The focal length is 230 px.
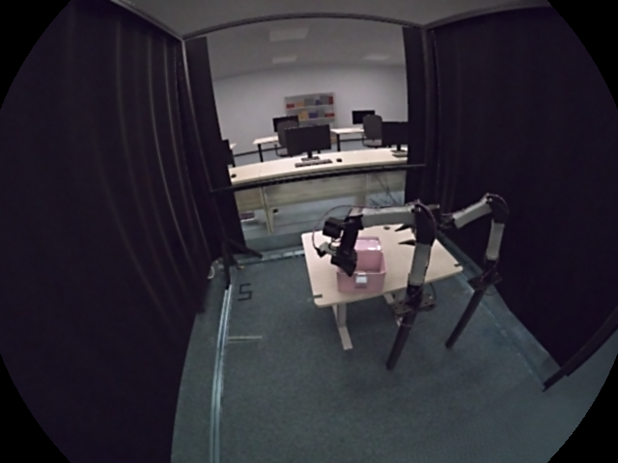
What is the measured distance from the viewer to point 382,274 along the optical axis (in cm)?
90.7

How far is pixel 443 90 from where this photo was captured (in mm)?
1490

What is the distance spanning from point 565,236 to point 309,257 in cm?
155.3

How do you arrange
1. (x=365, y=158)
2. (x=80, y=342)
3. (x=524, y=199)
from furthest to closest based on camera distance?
1. (x=365, y=158)
2. (x=524, y=199)
3. (x=80, y=342)

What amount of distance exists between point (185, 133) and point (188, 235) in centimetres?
86.9

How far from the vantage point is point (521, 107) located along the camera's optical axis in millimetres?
815

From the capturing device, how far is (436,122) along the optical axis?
74.00 inches

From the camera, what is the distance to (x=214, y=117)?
1662 mm

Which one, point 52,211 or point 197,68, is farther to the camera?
point 197,68

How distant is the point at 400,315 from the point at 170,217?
1.484m

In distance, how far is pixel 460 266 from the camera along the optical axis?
40.37 inches

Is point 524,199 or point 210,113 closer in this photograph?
point 524,199

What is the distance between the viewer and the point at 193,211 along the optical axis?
1804mm

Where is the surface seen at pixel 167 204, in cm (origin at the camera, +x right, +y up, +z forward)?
(-94.4, 18.4, 132.1)

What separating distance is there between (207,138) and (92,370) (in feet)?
5.937

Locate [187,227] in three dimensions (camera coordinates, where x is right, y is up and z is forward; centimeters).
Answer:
(-97.3, 3.5, 166.3)

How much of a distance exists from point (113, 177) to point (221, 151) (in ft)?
3.799

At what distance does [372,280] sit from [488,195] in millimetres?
630

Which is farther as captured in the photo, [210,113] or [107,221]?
[210,113]

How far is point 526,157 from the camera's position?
0.911 metres

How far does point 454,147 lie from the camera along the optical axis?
159.8 cm

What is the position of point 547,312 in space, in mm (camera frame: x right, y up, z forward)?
(1513, -511, 810)

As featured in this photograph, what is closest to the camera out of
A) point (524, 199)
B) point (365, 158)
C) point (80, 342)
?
point (80, 342)
